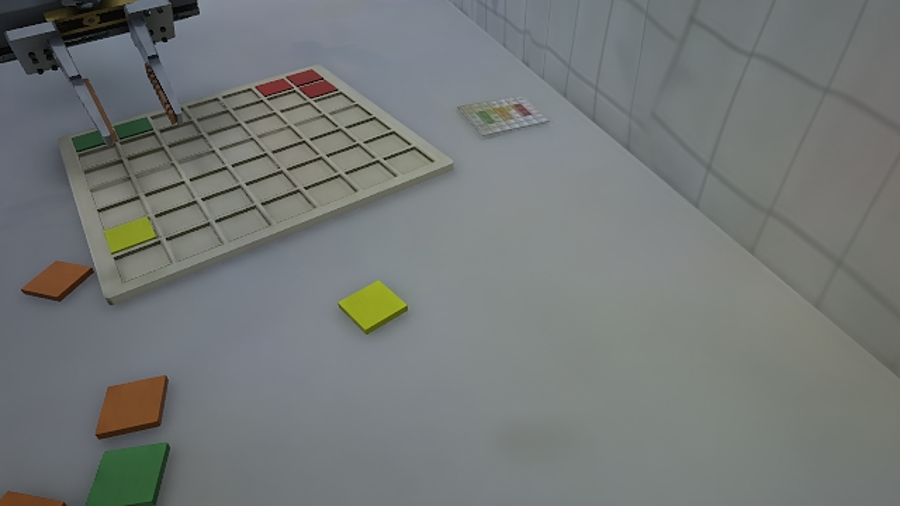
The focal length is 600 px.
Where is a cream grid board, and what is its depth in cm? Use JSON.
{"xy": [321, 159], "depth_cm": 40.7}
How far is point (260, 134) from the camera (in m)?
0.436
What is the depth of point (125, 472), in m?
0.228
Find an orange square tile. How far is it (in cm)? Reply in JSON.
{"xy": [69, 274], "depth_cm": 32.4}
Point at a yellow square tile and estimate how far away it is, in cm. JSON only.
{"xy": [374, 298], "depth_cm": 29.5}
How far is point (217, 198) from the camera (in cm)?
37.7
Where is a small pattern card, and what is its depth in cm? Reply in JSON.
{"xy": [490, 114], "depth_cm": 44.6}
